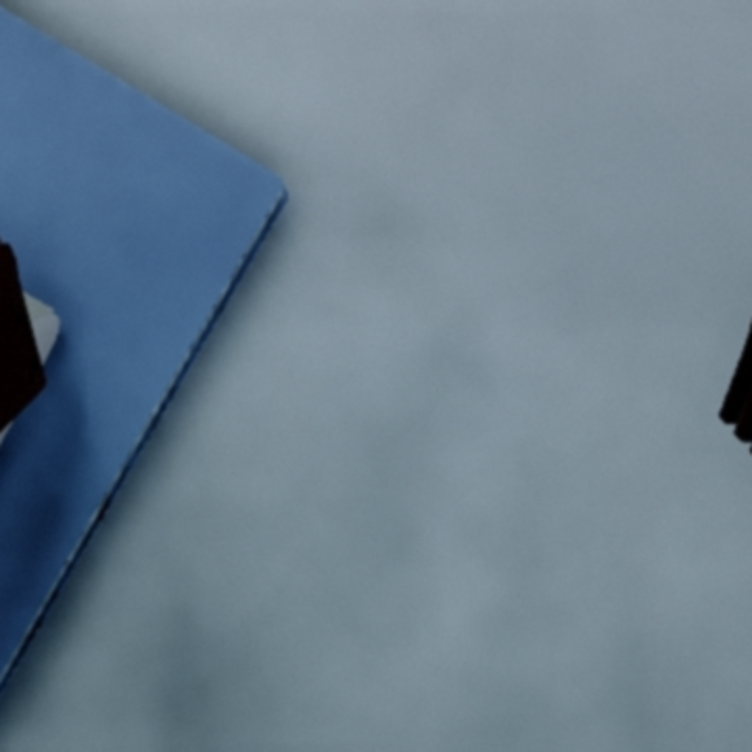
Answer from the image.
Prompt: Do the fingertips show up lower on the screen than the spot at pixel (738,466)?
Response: no

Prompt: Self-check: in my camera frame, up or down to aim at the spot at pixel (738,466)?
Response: down

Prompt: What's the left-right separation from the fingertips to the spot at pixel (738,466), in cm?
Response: right 8.1cm

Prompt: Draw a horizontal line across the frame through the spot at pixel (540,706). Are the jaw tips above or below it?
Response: above

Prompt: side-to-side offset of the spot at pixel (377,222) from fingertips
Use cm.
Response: left 0.1cm

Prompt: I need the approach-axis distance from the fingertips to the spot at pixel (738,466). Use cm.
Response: 4.0cm

